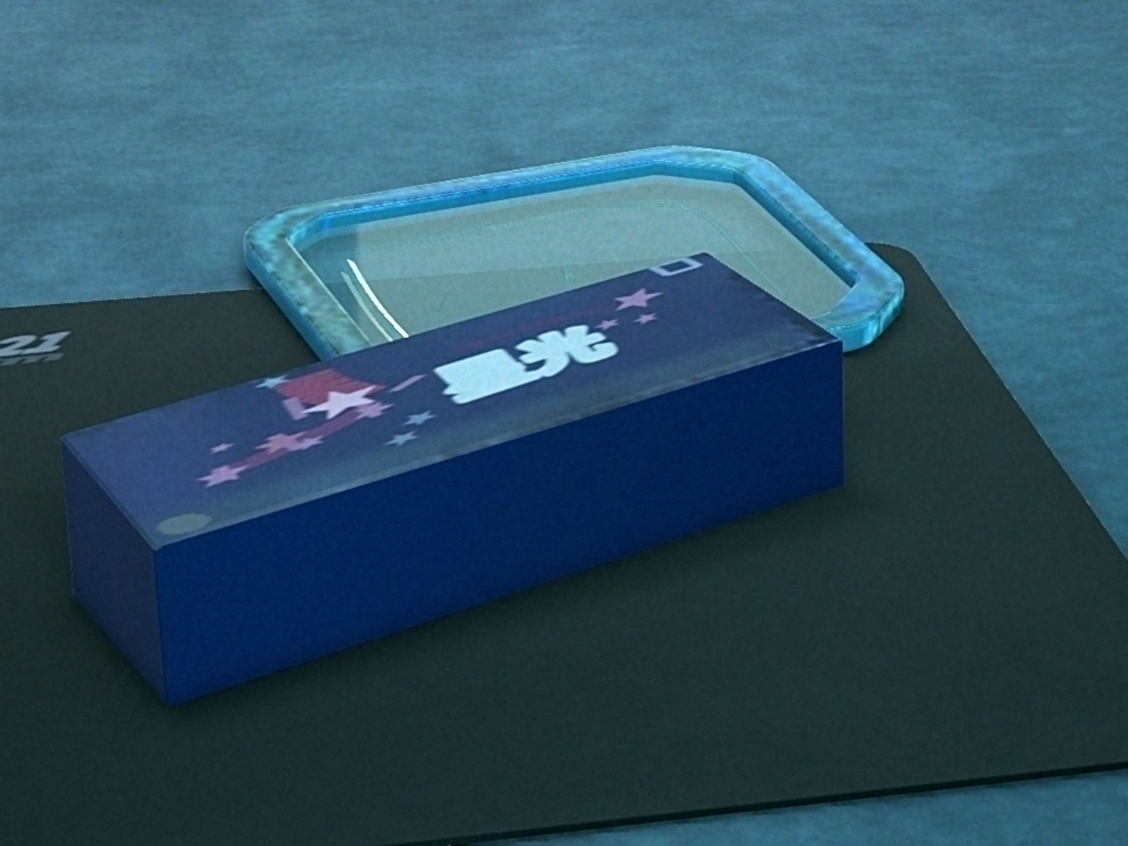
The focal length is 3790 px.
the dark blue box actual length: 17.2 centimetres.
